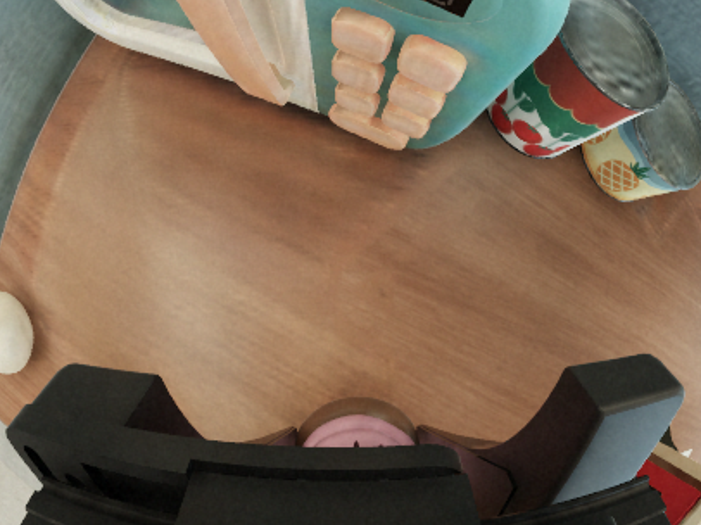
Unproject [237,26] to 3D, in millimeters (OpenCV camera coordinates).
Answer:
(-32, -66, 89)

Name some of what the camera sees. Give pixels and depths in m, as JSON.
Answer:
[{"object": "cream coloured toy food", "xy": [7, 353], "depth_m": 0.148}]

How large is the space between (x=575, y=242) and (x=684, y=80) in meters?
0.12

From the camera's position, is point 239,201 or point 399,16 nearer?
point 399,16

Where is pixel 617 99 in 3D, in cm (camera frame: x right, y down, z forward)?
(9.8, -5.9, 10.5)

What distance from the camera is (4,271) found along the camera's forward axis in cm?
17.8

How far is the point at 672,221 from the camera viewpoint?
0.622 feet

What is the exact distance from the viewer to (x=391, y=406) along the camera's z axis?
139mm

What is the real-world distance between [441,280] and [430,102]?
98 millimetres

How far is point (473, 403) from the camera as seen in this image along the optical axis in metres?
0.19

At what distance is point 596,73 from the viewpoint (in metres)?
0.11

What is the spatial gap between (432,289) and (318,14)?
135 millimetres

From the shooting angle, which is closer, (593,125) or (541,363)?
(593,125)

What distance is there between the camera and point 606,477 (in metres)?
0.05

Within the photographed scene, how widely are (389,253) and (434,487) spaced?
0.15m

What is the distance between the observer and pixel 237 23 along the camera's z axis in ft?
0.29

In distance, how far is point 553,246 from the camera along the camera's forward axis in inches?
7.35

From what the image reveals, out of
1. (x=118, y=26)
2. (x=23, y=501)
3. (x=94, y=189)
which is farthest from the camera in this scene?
(x=23, y=501)
